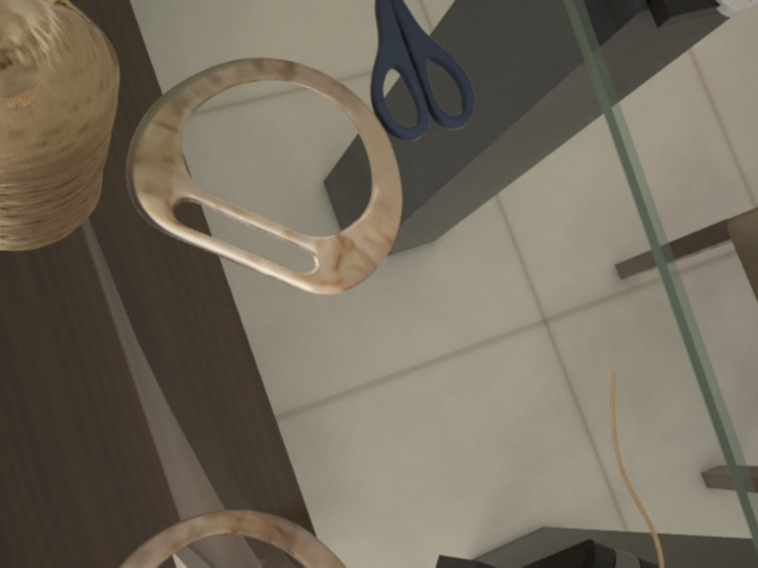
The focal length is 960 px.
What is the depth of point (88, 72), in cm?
41.8
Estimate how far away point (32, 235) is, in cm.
49.9
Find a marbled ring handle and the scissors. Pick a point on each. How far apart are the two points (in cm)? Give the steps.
Marbled ring handle: at (372, 233), depth: about 58.9 cm
Scissors: at (404, 56), depth: about 62.0 cm
Gap across the image: about 11.8 cm
Depth gap = 62.0 - 58.9 = 3.1 cm
Total distance = sqrt(gap across the image^2 + depth gap^2) = sqrt(11.8^2 + 3.1^2) = 12.2 cm
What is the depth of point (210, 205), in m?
0.565
